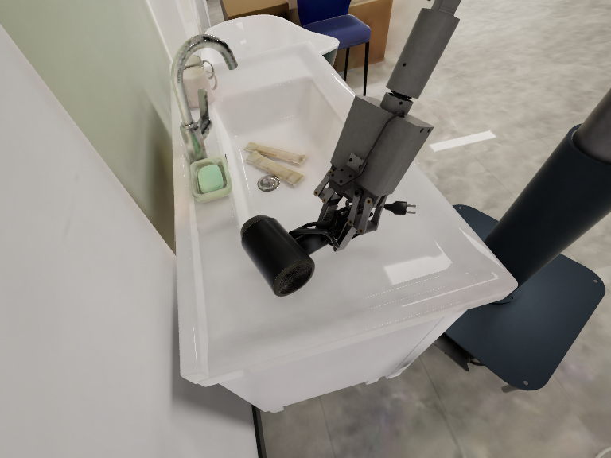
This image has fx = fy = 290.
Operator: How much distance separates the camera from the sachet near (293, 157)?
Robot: 885 mm
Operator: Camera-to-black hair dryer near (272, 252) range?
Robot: 402 mm
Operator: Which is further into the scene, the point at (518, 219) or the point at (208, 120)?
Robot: the point at (518, 219)
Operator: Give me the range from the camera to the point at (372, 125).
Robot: 365 mm
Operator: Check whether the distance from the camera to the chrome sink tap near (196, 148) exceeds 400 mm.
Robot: yes
